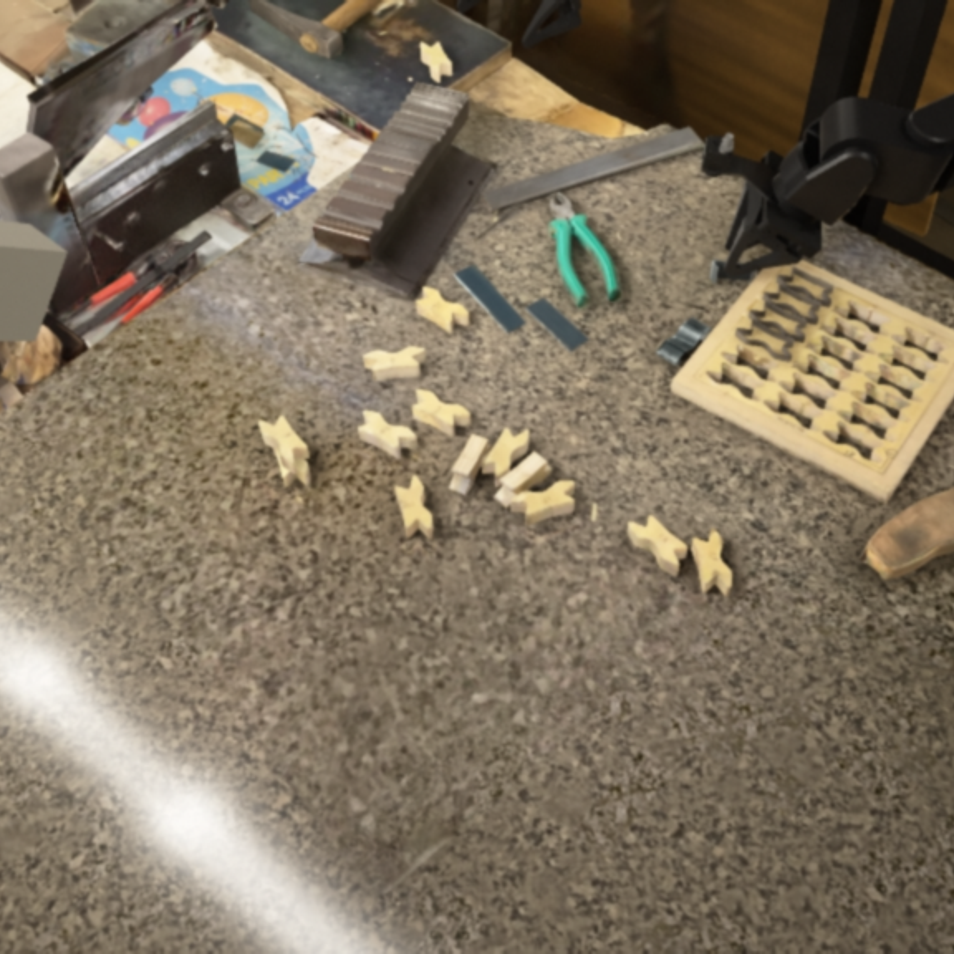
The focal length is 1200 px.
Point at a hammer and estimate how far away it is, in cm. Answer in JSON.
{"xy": [332, 25], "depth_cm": 144.2}
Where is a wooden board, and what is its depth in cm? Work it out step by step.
Position in the image: (785, 308)
Opposite edges: (725, 314), (937, 424)
Size in the image = √((937 − 725)² + (424 − 314)²) = 239 px
Physical size ≈ 22.8 cm
Depth = focal length × physical size ÷ size in the image = 1200 × 22.8 ÷ 239 = 114.5 cm
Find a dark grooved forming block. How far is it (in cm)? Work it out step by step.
Position in the image: (416, 201)
Opposite edges: (359, 162), (455, 223)
Size in the image = √((455 − 359)² + (223 − 162)²) = 114 px
Physical size ≈ 11.9 cm
Depth = focal length × physical size ÷ size in the image = 1200 × 11.9 ÷ 114 = 125.3 cm
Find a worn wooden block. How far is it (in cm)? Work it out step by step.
Position in the image: (936, 527)
Opposite edges: (920, 500), (945, 554)
Size in the image = √((945 − 920)² + (554 − 500)²) = 60 px
Physical size ≈ 5.1 cm
Depth = focal length × physical size ÷ size in the image = 1200 × 5.1 ÷ 60 = 102.0 cm
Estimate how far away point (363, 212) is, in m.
1.187
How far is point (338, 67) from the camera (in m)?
1.432
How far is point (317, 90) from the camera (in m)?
1.407
